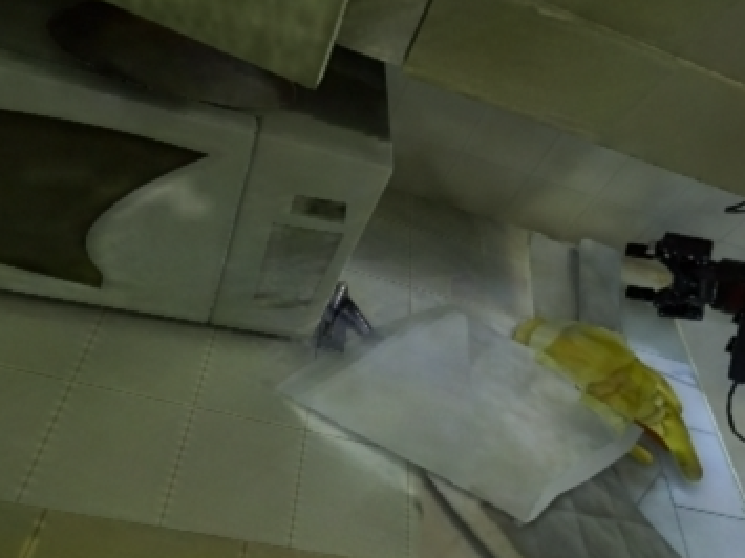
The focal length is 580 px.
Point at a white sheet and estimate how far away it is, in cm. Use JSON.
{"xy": [471, 391], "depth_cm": 64.6}
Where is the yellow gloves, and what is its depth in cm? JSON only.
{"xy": [603, 355], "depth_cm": 71.2}
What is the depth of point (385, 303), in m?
0.714
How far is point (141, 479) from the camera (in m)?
0.494
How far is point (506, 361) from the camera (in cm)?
69.1
